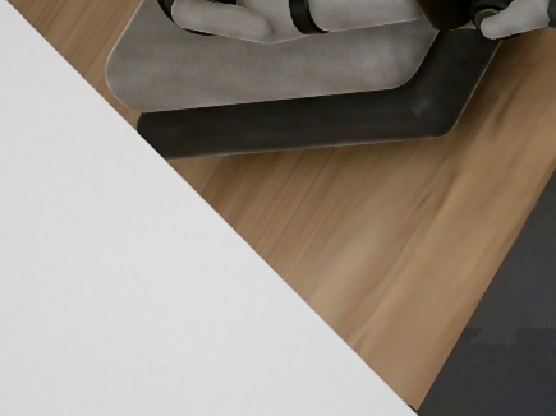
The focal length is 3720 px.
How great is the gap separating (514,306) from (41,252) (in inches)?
45.35

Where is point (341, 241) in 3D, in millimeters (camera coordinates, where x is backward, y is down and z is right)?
(-3994, 36, 69)

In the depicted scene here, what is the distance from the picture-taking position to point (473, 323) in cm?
370.5

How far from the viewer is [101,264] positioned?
8.643 ft

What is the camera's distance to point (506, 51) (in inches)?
158.77

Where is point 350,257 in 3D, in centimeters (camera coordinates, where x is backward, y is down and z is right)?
(-396.3, 5.2, 7.8)

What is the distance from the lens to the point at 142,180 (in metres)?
2.659

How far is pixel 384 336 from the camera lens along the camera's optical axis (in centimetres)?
382.4

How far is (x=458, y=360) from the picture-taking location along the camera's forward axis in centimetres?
368.1

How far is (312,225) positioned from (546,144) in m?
0.318

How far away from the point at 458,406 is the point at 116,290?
3.404 ft

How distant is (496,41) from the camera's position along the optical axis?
3.955 metres

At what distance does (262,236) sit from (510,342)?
531 millimetres

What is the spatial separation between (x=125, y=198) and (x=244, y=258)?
117 mm

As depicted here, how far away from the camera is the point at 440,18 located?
12.283ft

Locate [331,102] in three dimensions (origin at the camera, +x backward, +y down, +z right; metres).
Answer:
(-3.985, -0.113, 0.058)

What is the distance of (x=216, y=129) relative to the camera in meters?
4.130
